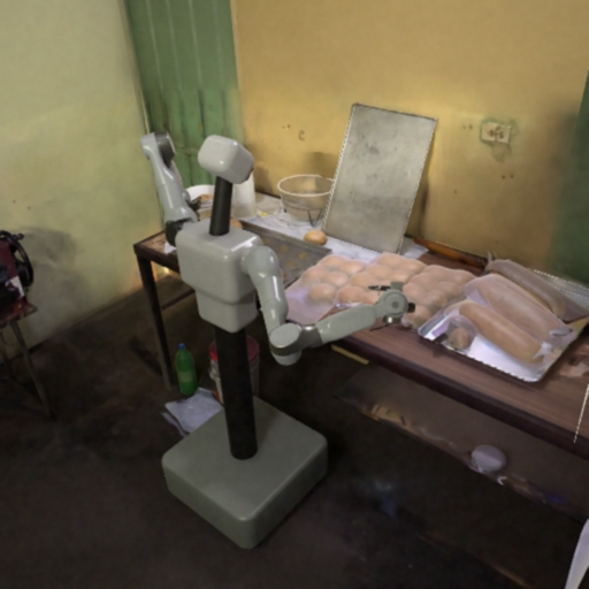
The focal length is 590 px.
Which is the closer of the two, the silver baking tray at [367, 220] or the smooth silver tray at [486, 356]? Tell me briefly. The closer one is the smooth silver tray.
Calculate the distance from the green bottle at [185, 382] to the bowl at [308, 188]. Tell me briefly. About 1.30 meters.
Farther one, the green bottle at [185, 382] or the long loaf at [509, 349]? Tell me briefly. It would be the green bottle.
Camera-to-bowl at [308, 188] range? Tell me briefly. Somewhere near 3.20 meters.
How far back from the lens is the spot at [258, 300]? Tell me briefly. Somewhere near 2.48 meters.
